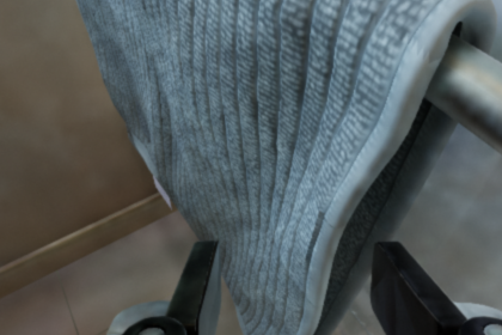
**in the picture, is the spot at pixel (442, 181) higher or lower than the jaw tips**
The spot at pixel (442, 181) is higher in the picture.

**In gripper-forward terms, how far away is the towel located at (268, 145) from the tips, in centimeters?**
That'd be 3.6 cm.

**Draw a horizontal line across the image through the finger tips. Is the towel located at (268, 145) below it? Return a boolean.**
False.

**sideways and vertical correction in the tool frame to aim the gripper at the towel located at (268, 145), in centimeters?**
The gripper should go 0.7 cm to the left and 2.9 cm up.

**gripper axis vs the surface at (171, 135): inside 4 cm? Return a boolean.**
False

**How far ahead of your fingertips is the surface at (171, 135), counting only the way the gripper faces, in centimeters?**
It's 18.3 cm.

